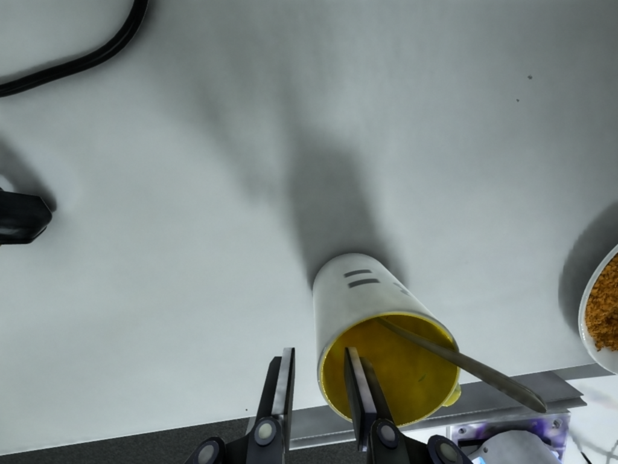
Query: how far away is the metal spoon at pixel (468, 365) from the camera in this shot
Roughly is fine. Use a full sentence.
Result: Judging by eye, the metal spoon at pixel (468, 365) is 4 inches from the camera.
Query: Along the viewing direction, how far away is the point at (602, 345)? Roughly is fine. Use a full sentence.
Result: The estimated depth of the point at (602, 345) from the camera is 8 inches.
Query: Okay, the point at (239, 78) versus the point at (431, 252): which one's closer to the camera? Use a full sentence.
Result: Of the two, the point at (239, 78) and the point at (431, 252), the one nearest the camera is the point at (239, 78).
Query: What's the camera's distance to the point at (342, 29)? Roughly is fine. Use a full sentence.
Result: The point at (342, 29) is at a depth of 6 inches.
Query: The point at (84, 145): more than 5 inches from the lens or not?
Result: yes
Query: depth of the point at (66, 2)
Roughly is fine. Use a full sentence.
Result: The distance from the camera to the point at (66, 2) is 6 inches.
Query: Give the depth of the point at (73, 124) relative to the camera. Roughly is fine. Use a full sentence.
Result: The scene depth at the point at (73, 124) is 7 inches.
